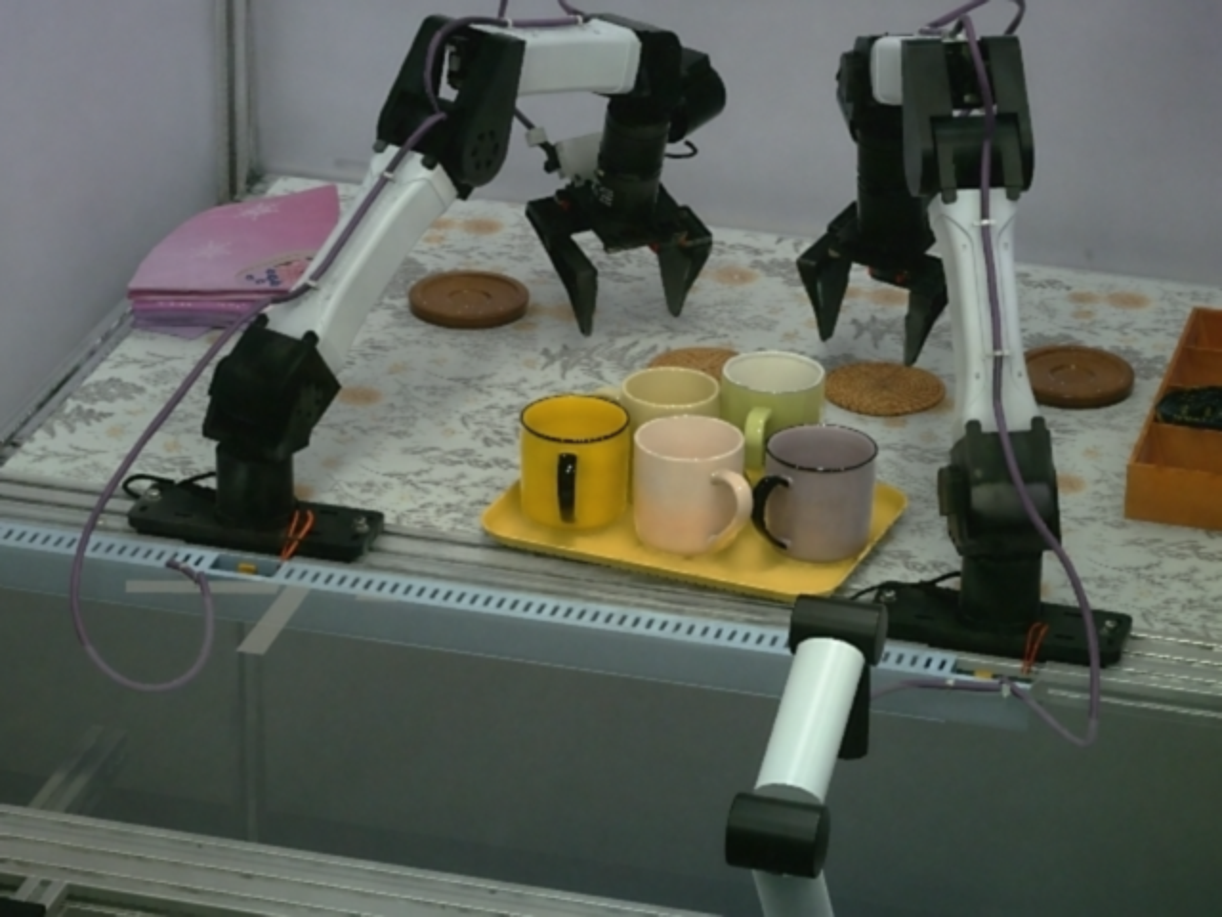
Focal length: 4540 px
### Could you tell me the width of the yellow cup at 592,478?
Approx. 0.1 metres

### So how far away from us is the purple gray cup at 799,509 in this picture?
Approx. 3.6 metres

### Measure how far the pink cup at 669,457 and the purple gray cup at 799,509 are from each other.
Approx. 0.1 metres

